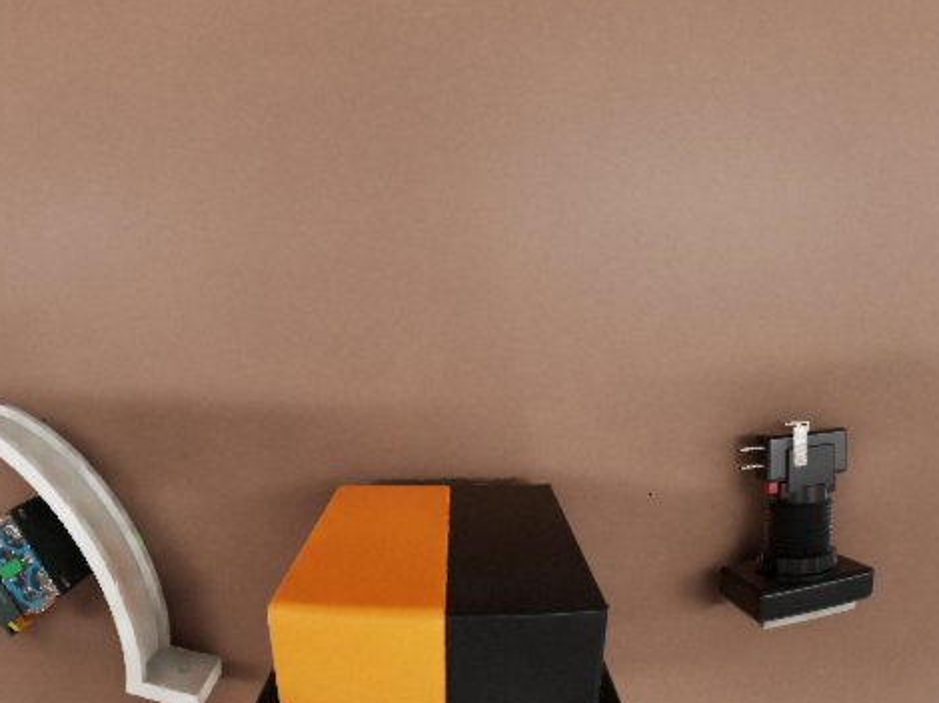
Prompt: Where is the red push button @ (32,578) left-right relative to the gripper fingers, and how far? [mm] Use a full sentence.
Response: To be in line with the red push button @ (32,578), the fingertips should slide 139 mm left.

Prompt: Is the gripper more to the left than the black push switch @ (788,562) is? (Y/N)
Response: Y

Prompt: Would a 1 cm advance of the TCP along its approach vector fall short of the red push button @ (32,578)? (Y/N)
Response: Y

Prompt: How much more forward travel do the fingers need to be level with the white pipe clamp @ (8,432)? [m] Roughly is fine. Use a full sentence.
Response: The along-axis distance from the fingertips to the white pipe clamp @ (8,432) works out to 0.04 m.

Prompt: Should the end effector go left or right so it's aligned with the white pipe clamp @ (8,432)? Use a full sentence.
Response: From the hand's current position, the white pipe clamp @ (8,432) is to the left.

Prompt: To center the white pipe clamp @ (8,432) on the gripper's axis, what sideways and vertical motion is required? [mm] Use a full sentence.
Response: Aligning the claw with the white pipe clamp @ (8,432) in the end effector's frame takes 153 mm left and 44 mm up.

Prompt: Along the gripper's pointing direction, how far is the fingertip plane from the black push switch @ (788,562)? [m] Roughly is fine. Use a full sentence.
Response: Only counting the approach direction, the black push switch @ (788,562) is forward of the fingertip plane by 0.03 m.

